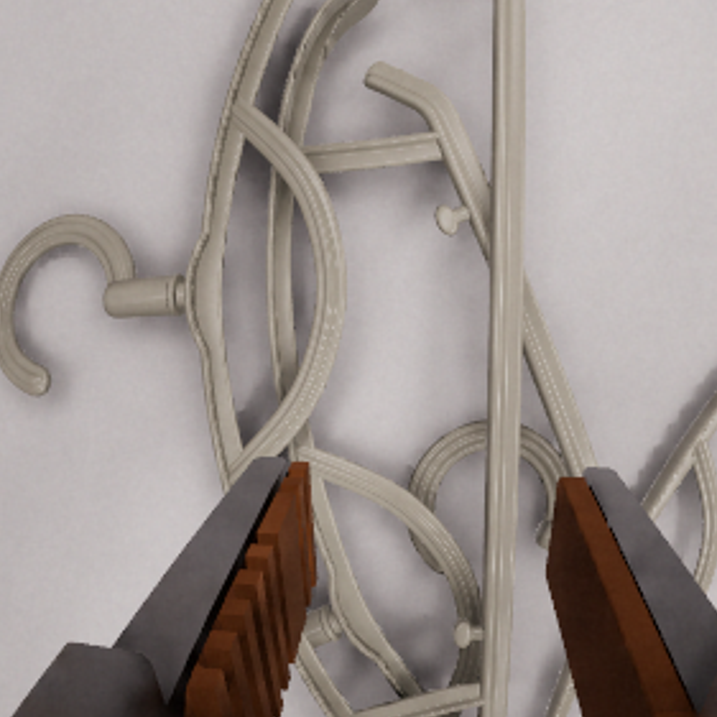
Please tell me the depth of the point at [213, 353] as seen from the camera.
approx. 194 mm

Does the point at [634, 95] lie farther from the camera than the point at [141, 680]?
yes

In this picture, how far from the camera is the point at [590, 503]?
approx. 60 mm

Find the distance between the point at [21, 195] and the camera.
approx. 208 mm

